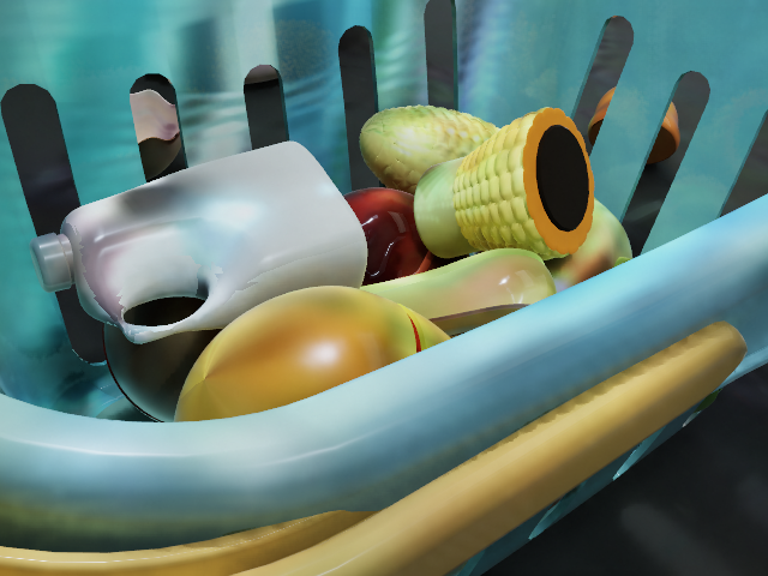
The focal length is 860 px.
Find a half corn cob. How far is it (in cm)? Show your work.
Location: (547, 162)
Edge pixels: (417, 183), (594, 183)
Span in the image = 594 - 417 = 177 px
Physical span ≈ 5.0 cm
Distance from the camera = focal length * physical span / span in the image = 860 * 5.0 / 177 = 24.3 cm
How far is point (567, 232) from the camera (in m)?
0.230
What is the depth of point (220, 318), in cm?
18.1
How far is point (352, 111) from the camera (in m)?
0.392
